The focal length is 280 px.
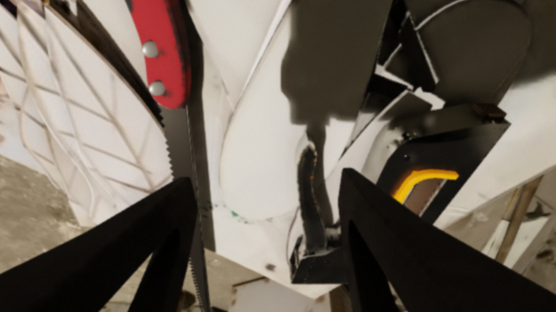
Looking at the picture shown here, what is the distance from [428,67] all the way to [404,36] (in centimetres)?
2.1

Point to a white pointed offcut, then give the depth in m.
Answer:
(78, 201), 0.197 m

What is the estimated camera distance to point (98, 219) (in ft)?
0.672

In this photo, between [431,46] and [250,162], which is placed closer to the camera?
[431,46]

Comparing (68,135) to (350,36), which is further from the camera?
(68,135)

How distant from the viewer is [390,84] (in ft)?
0.468

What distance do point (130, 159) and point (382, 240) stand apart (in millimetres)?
169

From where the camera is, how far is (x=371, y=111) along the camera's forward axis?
0.158 metres

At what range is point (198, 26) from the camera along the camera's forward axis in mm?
134

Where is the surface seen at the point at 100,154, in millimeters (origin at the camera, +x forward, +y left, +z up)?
(169, 105, 1)

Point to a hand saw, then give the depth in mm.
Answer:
(173, 73), 136 mm

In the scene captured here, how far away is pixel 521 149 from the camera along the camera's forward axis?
0.179 metres

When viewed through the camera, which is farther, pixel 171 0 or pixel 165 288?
pixel 171 0

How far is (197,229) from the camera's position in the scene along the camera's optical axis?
0.209m

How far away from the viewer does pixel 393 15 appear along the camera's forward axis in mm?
131

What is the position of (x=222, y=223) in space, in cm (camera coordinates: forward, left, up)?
(22.7, 4.4, -5.5)

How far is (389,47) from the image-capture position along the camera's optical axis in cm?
14.0

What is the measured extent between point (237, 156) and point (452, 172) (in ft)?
0.412

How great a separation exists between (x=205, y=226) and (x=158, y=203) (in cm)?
17.6
